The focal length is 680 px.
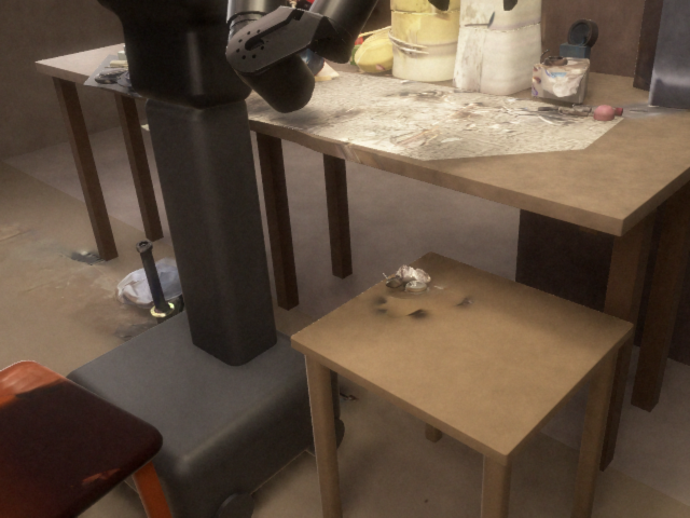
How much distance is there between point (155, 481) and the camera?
1.128m

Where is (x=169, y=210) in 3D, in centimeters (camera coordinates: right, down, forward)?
(-36.3, -9.9, 140.1)

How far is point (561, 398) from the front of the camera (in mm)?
994

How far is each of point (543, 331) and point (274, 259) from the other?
3.604 ft

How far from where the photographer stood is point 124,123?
7.961 feet

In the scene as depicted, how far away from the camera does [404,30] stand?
5.399 feet

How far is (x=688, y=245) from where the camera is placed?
4.756 feet

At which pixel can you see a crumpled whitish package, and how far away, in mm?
[556,84], 1414 mm

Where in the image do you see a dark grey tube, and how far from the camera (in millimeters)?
(147, 255), 1846 millimeters

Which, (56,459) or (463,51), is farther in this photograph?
(463,51)

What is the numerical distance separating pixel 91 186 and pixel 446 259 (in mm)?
1513

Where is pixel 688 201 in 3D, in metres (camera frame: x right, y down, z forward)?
(0.702, -0.118, 1.382)

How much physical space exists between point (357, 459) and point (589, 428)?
1.809 ft

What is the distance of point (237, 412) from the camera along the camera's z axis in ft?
4.445

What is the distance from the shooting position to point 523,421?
95.7 centimetres

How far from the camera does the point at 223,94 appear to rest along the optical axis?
1.213 m

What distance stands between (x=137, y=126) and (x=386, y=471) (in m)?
1.572

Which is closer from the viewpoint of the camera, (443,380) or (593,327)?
(443,380)

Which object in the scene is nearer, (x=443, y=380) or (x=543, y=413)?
(x=543, y=413)
